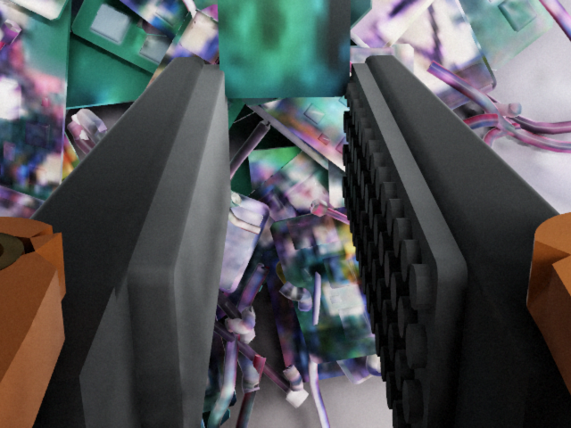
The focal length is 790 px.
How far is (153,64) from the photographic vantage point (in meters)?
0.163

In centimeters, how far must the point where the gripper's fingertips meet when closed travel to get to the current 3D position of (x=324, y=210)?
4.0

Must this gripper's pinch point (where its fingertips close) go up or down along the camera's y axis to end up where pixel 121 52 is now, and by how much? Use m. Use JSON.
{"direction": "up", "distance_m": 0.023}

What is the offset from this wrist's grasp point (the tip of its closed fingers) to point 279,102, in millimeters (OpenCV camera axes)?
(-1, -11, 43)

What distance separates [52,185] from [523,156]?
0.341 ft

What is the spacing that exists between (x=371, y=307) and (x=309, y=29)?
4.1cm

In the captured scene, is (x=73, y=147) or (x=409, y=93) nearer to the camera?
(x=409, y=93)

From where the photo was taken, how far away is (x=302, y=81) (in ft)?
0.344

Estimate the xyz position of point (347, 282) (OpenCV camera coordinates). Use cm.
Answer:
(1.3, 1.4, 15.9)

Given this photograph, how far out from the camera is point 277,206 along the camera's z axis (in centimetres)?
16.5

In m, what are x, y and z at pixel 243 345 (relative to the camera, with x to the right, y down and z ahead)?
(-0.009, 0.029, 0.172)

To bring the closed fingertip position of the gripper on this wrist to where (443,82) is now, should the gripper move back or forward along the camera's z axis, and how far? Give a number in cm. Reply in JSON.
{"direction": "forward", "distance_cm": 5.2}

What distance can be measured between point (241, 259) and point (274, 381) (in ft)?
0.101

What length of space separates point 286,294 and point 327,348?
15mm

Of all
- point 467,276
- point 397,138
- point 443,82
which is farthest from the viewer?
point 443,82

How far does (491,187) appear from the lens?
0.203ft

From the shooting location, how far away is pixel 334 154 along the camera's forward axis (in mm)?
155

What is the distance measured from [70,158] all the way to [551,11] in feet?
0.370

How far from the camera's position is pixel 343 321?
0.531 ft

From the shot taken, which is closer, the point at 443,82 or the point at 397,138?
the point at 397,138

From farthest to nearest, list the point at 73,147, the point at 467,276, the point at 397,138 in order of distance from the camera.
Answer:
the point at 73,147
the point at 397,138
the point at 467,276

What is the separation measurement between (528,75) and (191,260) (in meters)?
0.134

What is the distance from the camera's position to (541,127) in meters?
0.171

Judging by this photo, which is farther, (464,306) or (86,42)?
(86,42)

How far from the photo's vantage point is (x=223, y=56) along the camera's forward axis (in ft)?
0.341

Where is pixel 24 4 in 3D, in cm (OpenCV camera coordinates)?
(-5.0, -4.0, 15.2)

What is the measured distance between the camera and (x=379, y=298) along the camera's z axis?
73mm
